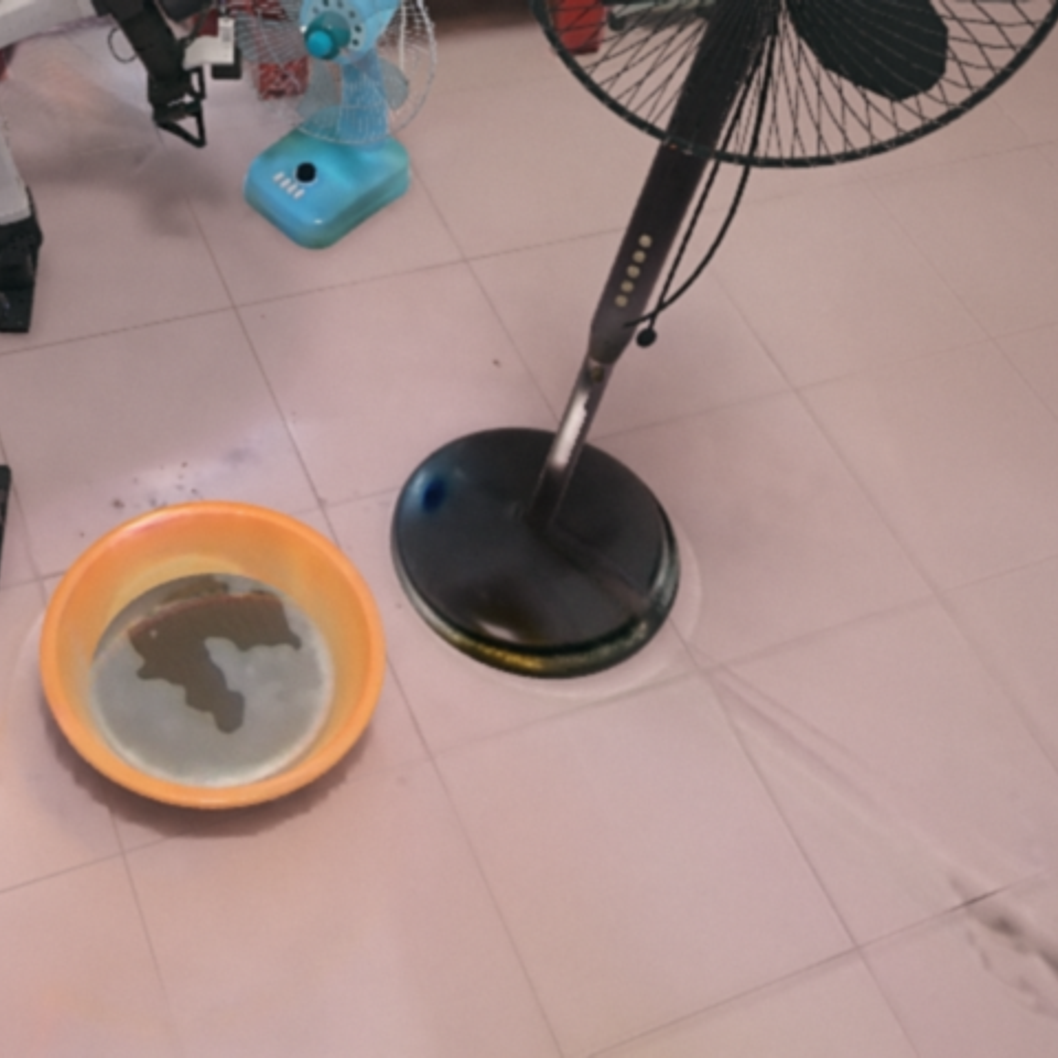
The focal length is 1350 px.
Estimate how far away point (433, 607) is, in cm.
181.4
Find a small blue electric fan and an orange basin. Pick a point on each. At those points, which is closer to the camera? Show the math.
Small blue electric fan: at (298, 186), depth ≈ 221.1 cm
Orange basin: at (236, 620), depth ≈ 176.4 cm
Depths: 176.4 < 221.1
Closer: orange basin
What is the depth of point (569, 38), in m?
2.532
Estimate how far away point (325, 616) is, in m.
1.763
